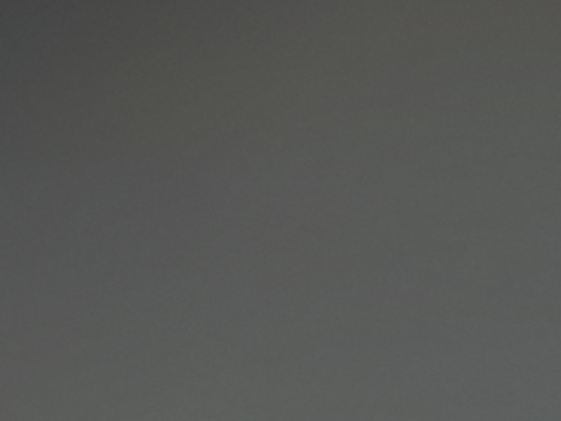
true distance point (184, 63) to point (236, 314) (cm) = 12.6
point (184, 63) distance from lens (cm) = 32.6
point (267, 254) depth from viewpoint (cm) = 26.4
nearest to cam (point (236, 314)|point (245, 79)) = point (236, 314)
Euclidean distance point (261, 400) to point (267, 254) (cm) = 5.5
camera depth of point (151, 259) (cm) = 26.2
